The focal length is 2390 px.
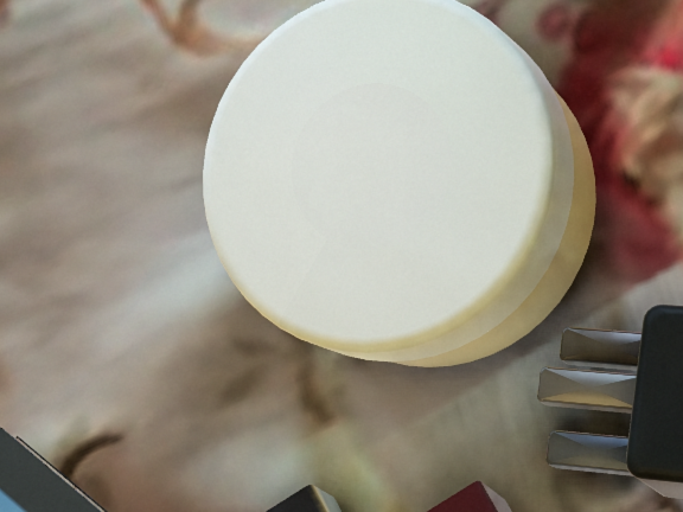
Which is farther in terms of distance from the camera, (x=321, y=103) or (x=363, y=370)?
(x=363, y=370)

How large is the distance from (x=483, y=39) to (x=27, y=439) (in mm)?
125

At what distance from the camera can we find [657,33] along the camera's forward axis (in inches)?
16.77

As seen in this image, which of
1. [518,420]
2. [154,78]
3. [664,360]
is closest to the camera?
[664,360]

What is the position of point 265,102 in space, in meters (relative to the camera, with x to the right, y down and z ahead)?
(-0.013, -0.026, 0.403)

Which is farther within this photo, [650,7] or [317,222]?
[650,7]

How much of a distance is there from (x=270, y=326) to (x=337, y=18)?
6.3cm

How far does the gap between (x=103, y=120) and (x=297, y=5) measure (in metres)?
0.045

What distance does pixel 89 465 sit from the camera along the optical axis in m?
0.446

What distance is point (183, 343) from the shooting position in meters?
0.438

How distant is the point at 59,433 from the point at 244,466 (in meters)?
0.038

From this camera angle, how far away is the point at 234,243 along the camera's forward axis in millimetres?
401

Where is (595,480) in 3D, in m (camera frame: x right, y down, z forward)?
(0.044, 0.039, 0.412)

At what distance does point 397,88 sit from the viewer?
396 millimetres

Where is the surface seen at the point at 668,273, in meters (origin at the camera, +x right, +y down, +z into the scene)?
(0.057, 0.003, 0.420)

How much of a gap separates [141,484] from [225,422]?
0.020 meters

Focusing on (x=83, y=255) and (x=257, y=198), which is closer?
(x=257, y=198)

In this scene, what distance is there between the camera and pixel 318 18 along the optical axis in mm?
403

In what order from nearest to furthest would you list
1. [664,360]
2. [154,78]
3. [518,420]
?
[664,360] → [518,420] → [154,78]

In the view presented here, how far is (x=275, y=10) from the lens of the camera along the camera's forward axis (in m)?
0.449

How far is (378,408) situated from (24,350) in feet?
0.241

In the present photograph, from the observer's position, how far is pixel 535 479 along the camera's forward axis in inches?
16.37

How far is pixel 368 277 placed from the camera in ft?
1.287
